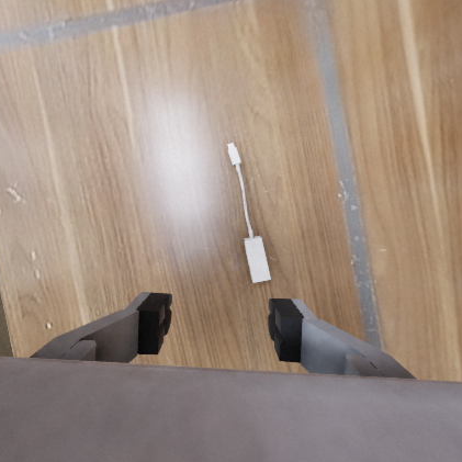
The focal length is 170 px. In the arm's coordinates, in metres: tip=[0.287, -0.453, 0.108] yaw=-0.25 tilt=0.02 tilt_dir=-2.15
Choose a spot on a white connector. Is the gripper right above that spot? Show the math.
White connector: pixel (255, 255)
Going straight down, the gripper lands at: (222, 247)
Error right in the picture ≈ 0.038 m
Error up in the picture ≈ -0.003 m
Picture right, in the arm's axes = (cos(yaw), sin(yaw)) = (cos(-0.25), sin(-0.25)) = (0.969, -0.247)
Picture up, in the arm's axes = (-sin(yaw), cos(yaw)) = (0.247, 0.969)
Move = error right × picture right + error up × picture up = 0.038 × (0.969, -0.247) + (-0.003) × (0.247, 0.969) = (0.036, -0.012) m
New position = tip + move = (0.287, -0.453) + (0.036, -0.012) = (0.323, -0.465) m
Distance to move = √(0.036² + (-0.012)²) = 0.038 m
Lined up (within 0.02 m)? 0.038 ≥ 0.02, so no
